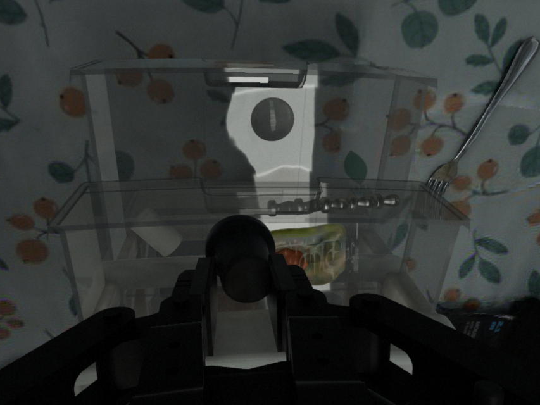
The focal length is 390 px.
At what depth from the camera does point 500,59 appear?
352 millimetres

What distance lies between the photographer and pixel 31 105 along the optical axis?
320 millimetres

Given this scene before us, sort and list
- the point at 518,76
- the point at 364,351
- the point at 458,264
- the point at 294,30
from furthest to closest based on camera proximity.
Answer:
the point at 458,264 > the point at 518,76 > the point at 294,30 > the point at 364,351

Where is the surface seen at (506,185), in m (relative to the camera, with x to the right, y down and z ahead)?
(0.245, -0.017, 0.410)

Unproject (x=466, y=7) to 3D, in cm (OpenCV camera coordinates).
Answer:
(16.4, -16.3, 32.9)

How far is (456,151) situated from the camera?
1.269 ft

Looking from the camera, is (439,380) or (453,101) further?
(453,101)

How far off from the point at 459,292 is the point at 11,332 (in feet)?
1.68

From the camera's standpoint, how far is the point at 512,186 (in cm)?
41.2

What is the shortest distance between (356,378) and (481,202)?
0.40 metres

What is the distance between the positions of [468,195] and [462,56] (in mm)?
143

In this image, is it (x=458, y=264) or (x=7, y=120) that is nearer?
(x=7, y=120)

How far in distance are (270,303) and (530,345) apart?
0.45 m

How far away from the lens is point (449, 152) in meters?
0.39

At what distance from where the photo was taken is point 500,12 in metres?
0.34

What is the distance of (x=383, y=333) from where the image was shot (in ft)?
0.33

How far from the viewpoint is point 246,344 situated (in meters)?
0.19

